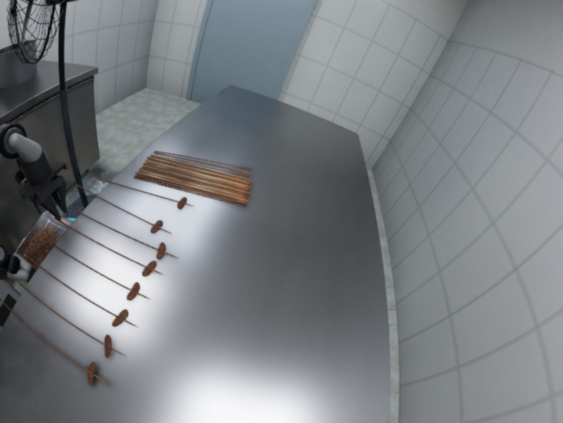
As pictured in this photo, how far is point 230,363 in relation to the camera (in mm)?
345

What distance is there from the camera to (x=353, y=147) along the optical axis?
109.5cm

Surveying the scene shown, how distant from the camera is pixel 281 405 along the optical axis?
317 millimetres

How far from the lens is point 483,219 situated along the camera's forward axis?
1029 millimetres

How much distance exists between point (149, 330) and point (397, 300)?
1.653 meters

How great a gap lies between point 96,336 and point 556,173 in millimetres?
1597

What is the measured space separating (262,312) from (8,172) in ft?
4.125

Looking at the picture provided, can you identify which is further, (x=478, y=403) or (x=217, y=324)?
(x=478, y=403)

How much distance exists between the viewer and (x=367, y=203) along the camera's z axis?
0.801 m

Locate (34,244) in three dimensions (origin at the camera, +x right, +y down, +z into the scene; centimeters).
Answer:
(-105.7, 13.9, 67.1)

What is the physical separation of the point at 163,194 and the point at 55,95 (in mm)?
979

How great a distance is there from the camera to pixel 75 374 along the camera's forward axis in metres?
0.227

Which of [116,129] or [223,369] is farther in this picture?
[116,129]

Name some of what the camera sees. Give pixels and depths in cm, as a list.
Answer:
- skewers (90,371): 23.8 cm
- tall black stand (61,62): 55.8 cm
- skewer (148,268): 40.0 cm

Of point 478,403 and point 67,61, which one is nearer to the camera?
point 478,403

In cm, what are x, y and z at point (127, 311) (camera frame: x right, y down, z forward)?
(-25.6, 16.6, 33.5)

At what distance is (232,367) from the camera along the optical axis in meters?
0.341

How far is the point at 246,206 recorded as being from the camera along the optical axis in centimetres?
60.3
